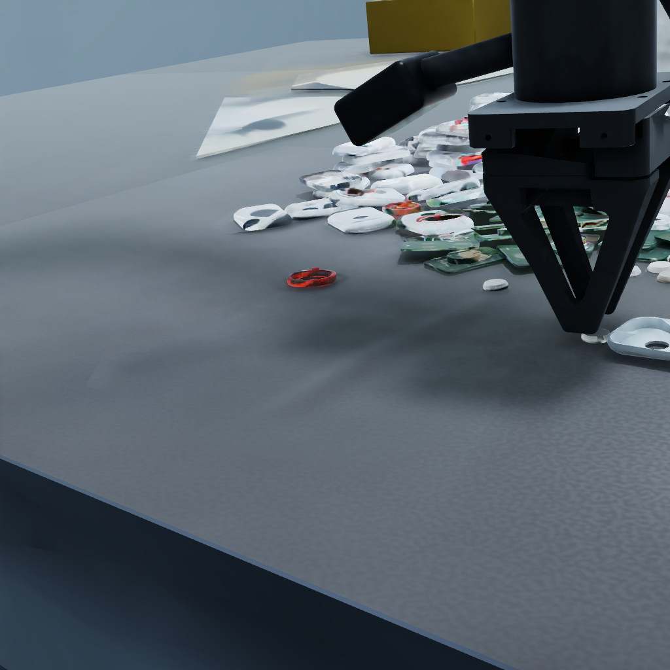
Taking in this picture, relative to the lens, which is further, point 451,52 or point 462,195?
point 462,195

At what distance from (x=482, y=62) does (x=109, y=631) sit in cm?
27.5

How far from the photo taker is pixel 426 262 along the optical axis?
0.59m

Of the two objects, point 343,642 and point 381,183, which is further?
point 381,183

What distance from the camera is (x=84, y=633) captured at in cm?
40.0

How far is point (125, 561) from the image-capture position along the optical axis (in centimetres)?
35.9

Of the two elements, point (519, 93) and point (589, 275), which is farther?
point (589, 275)

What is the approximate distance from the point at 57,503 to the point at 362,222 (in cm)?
34.8

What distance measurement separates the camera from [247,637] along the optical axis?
323mm

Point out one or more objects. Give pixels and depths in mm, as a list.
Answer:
- white cover (440, 222): 629 mm
- white sheet (287, 112): 1268 mm

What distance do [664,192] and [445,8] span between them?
1520 millimetres

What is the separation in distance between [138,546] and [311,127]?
842mm

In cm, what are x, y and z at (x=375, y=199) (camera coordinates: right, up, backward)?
(3.0, 9.8, -72.8)

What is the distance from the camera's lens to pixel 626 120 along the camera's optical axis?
1.186ft

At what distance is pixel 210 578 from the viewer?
326 mm

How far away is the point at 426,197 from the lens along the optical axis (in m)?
0.71

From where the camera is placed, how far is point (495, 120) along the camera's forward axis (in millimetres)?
385

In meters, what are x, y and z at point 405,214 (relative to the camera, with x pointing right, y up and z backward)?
(0.049, 0.084, -0.697)
